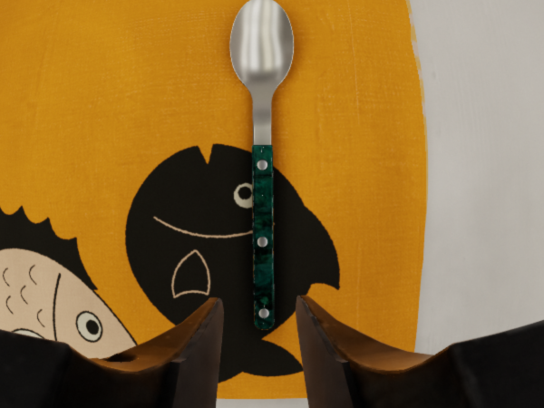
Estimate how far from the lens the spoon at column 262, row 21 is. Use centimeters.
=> approximately 19.5 centimeters
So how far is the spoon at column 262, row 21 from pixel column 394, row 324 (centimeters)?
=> approximately 22.4 centimeters
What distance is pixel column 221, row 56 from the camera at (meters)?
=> approximately 0.207 meters
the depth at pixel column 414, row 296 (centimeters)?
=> approximately 21.3 centimeters
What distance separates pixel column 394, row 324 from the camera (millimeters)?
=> approximately 212 millimeters
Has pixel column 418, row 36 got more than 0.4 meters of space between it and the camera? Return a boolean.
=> false
